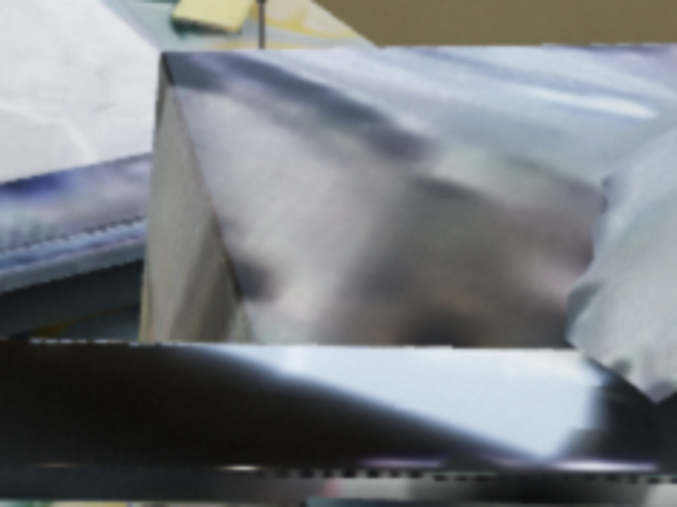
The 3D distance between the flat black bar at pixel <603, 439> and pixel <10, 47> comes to 0.259 m.
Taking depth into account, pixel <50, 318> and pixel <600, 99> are 0.176 m apart.
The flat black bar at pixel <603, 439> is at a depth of 0.162 m.
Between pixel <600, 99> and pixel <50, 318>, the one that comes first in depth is pixel <600, 99>.
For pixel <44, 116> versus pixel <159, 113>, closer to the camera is pixel <159, 113>.
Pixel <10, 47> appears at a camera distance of 0.380 m.
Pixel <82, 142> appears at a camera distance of 0.341 m.
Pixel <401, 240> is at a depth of 0.198 m.
